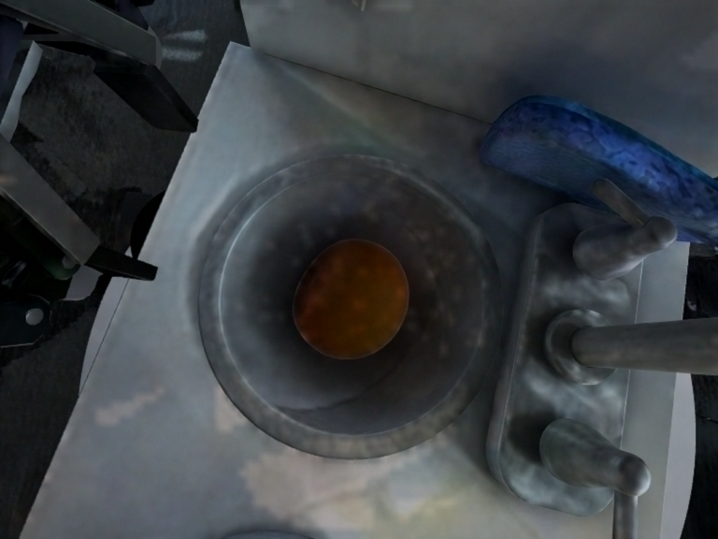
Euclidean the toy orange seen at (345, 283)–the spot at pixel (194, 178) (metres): 0.10
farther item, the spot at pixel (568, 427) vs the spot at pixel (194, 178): spot at pixel (194, 178)
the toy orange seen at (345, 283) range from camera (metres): 0.22
